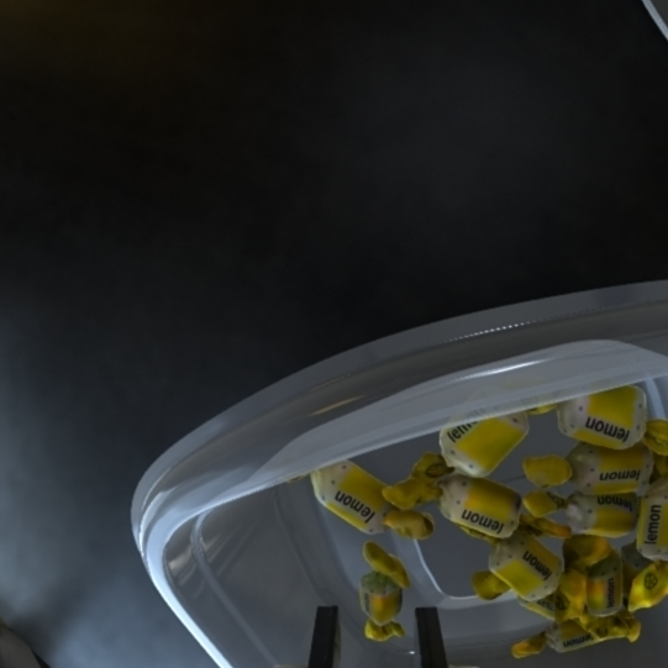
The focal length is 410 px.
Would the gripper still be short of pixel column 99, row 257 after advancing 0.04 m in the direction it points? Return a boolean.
false

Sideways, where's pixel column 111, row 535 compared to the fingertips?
left 0.139 m

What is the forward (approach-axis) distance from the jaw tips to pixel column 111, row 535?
0.049 m

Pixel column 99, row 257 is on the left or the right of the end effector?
left

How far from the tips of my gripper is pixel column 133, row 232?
0.156 m

